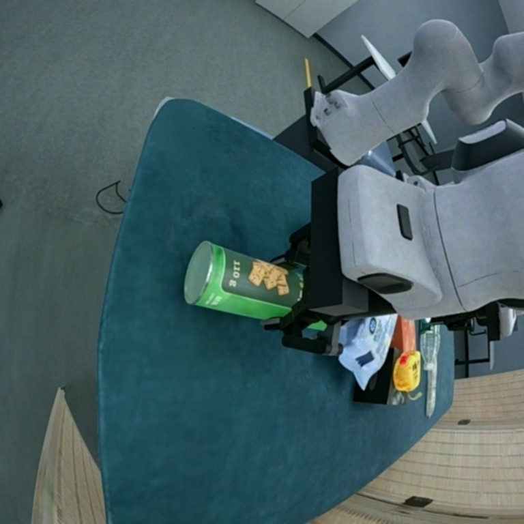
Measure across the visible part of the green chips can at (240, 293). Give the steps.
True size ≈ 6.0 cm
Endpoints: (233, 313), (253, 258)
Size in the image = √((253 - 233)² + (313 - 258)²) = 59 px
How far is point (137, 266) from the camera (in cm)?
26.7
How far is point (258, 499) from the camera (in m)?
0.276
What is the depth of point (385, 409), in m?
0.513
